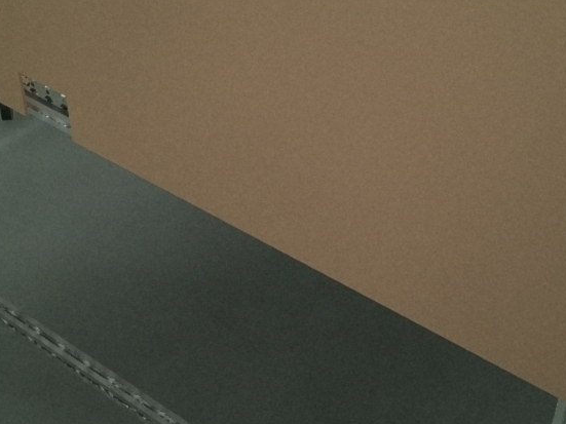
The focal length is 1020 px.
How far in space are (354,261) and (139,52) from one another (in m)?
0.346

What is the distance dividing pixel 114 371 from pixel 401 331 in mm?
573

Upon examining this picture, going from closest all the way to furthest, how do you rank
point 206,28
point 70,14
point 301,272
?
point 206,28 < point 70,14 < point 301,272

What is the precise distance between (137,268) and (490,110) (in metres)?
1.405

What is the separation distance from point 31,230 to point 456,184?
4.955ft

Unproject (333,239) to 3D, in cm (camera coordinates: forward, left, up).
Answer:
(112.1, -5.6, -3.1)

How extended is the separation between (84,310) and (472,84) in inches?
53.68

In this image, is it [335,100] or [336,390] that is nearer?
[335,100]

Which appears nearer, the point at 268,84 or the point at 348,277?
the point at 268,84

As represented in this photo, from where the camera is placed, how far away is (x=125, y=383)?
1710mm

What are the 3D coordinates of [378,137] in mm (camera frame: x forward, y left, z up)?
(999, -94, 74)

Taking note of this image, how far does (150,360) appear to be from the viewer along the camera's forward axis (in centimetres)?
198.5

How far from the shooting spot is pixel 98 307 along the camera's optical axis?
82.62 inches

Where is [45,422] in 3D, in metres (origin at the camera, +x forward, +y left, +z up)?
(1.866, 0.431, -0.383)

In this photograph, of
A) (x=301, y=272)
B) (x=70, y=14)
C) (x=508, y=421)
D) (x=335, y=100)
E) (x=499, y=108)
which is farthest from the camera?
(x=301, y=272)

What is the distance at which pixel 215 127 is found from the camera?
1155 mm

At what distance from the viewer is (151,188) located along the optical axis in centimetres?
241.2

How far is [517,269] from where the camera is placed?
0.970m

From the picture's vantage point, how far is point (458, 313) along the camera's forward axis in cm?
105.2

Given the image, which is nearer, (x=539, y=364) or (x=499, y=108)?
(x=499, y=108)

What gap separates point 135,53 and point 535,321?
0.545 meters

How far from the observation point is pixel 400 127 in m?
0.975

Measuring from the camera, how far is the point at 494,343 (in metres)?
1.040
